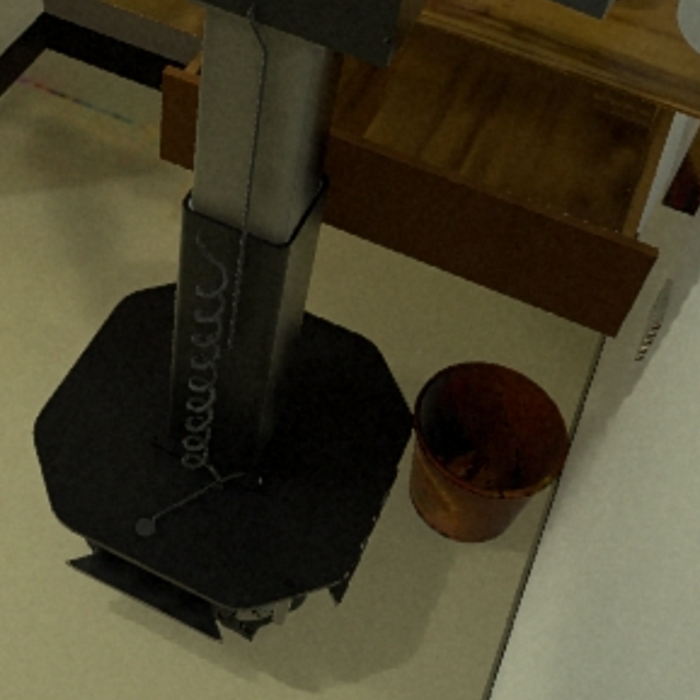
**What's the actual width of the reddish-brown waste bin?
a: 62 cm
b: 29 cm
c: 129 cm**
b

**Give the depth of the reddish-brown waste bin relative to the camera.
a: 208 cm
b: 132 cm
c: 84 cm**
a

